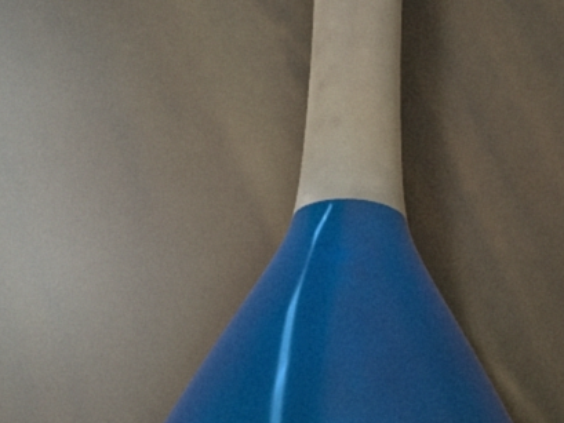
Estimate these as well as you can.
Query: What's the z-distance of the point at (68, 296) from the camera?
[a] 23.6 cm
[b] 12.7 cm
Result: b
Query: Check: the point at (133, 48) nearer than 6 cm to camera?
[a] Yes
[b] No
Result: b
Query: Guess how far the point at (275, 259) is from the lens.
[a] 18.1 cm
[b] 10.0 cm
Result: b
